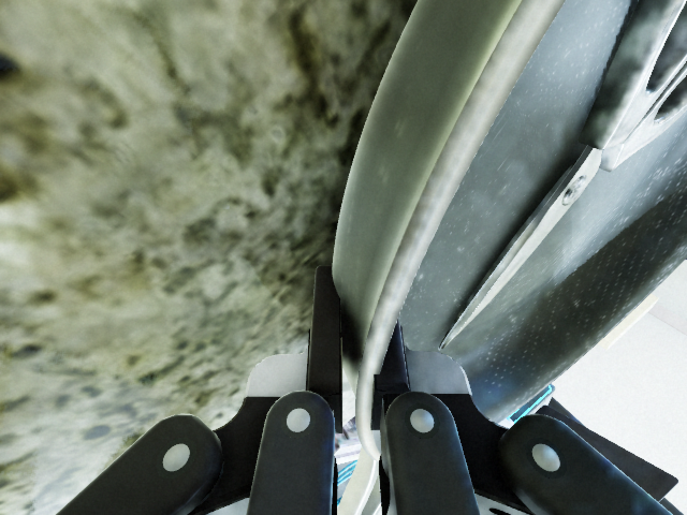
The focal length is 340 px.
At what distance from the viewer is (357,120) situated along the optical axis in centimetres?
8.4

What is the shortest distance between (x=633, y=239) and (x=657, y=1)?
0.176 m

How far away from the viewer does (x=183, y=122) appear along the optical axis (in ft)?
0.208

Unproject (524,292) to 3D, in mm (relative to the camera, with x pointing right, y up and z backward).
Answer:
(116, -22, -217)

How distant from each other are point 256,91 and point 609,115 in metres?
0.131

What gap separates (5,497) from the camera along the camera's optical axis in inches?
3.60

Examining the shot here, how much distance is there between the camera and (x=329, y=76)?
73mm

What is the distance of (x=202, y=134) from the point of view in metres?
0.066

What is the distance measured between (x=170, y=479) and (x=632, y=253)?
0.947 ft

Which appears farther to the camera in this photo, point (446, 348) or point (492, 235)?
point (446, 348)

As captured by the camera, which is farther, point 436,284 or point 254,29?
point 436,284

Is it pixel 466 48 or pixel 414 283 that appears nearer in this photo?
pixel 466 48

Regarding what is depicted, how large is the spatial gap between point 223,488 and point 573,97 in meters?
0.154

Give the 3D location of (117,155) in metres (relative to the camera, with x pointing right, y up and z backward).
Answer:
(-0.041, 0.018, -0.061)

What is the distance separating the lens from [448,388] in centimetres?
6.6

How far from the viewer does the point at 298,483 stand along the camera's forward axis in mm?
50

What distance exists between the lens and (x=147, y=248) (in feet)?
0.241

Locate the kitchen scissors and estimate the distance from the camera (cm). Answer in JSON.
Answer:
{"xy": [647, 94], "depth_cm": 12.3}
